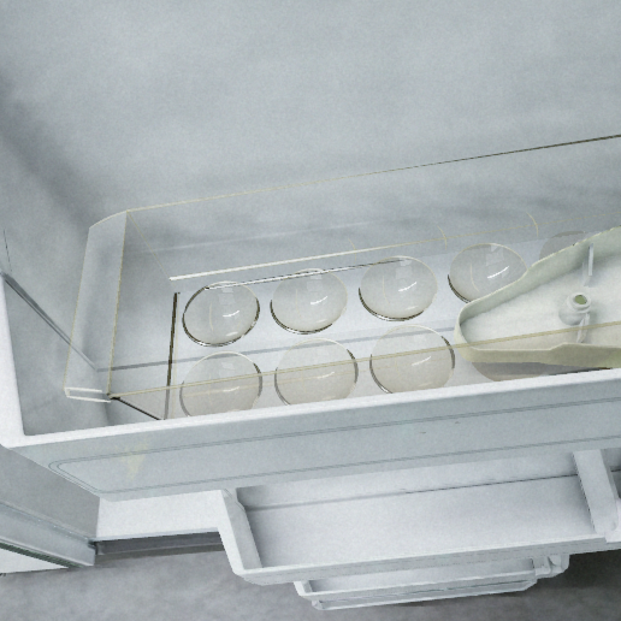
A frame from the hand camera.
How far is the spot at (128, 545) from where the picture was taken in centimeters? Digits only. 135.6
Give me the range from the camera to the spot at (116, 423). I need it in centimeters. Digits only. 32.0
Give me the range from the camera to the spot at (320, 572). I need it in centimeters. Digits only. 51.9
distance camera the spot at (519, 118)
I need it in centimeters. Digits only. 31.4
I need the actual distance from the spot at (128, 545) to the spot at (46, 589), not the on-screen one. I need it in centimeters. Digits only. 30.1
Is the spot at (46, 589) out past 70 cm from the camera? Yes
